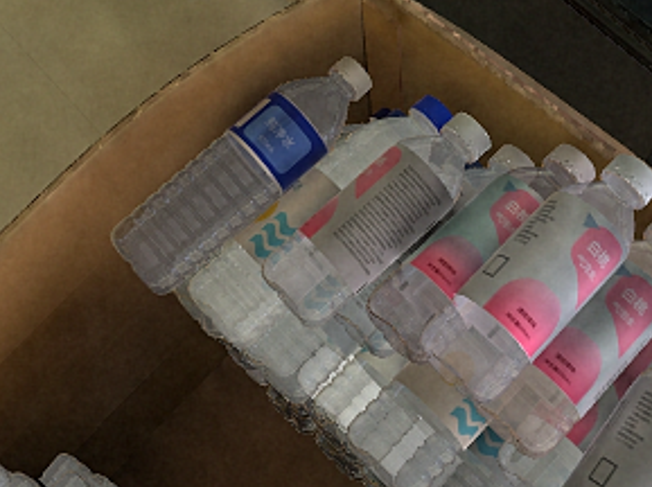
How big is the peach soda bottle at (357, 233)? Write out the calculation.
Physical size ~ 17.2 cm
Edges: (283, 301), (479, 124)
Size in the image = sqrt((479 - 283)**2 + (301 - 124)**2) = 264 px
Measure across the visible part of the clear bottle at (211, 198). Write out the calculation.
Physical size ~ 20.6 cm
Edges: (132, 268), (347, 82)
Size in the image = sqrt((347 - 132)**2 + (268 - 82)**2) = 284 px
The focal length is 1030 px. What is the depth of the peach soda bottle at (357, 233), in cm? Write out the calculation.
Distance from the camera = focal length * physical size / size in the image = 1030 * 17.2 / 264 = 67.1 cm
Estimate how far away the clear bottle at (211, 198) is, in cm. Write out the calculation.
Distance from the camera = focal length * physical size / size in the image = 1030 * 20.6 / 284 = 74.7 cm
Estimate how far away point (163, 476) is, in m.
1.006
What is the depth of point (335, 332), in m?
0.714
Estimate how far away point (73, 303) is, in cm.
76.2
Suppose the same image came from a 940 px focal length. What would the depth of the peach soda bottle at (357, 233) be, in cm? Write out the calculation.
Distance from the camera = focal length * physical size / size in the image = 940 * 17.2 / 264 = 61.2 cm
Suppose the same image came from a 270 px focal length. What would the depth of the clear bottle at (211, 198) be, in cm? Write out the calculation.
Distance from the camera = focal length * physical size / size in the image = 270 * 20.6 / 284 = 19.6 cm
